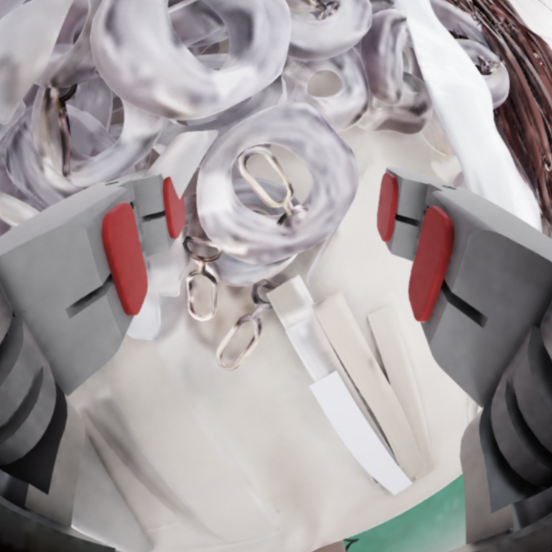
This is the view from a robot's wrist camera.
The vector from the strap coil at x=301, y=226 to the beige flat strip at x=398, y=355 has a length of 14.0 cm.
The nearer to the camera, of the point at x=46, y=360 and the beige flat strip at x=398, y=355, is the point at x=46, y=360.
In the depth comparison of the point at x=425, y=140 and the point at x=384, y=420, the closer one is the point at x=384, y=420.
The point at x=352, y=428 has a depth from the camera of 18.0 cm.
A straight line from the point at x=496, y=105 to the point at x=46, y=360 would be 37.1 cm long.
